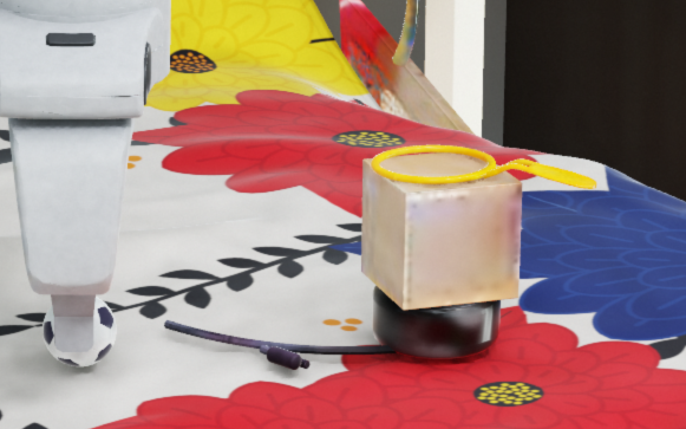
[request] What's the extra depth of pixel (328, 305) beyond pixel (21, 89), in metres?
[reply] 0.21m.
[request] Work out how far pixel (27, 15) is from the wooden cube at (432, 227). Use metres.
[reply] 0.21m.
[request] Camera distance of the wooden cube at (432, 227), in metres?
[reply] 1.28m.
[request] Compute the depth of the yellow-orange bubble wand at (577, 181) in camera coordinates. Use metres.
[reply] 1.27m.
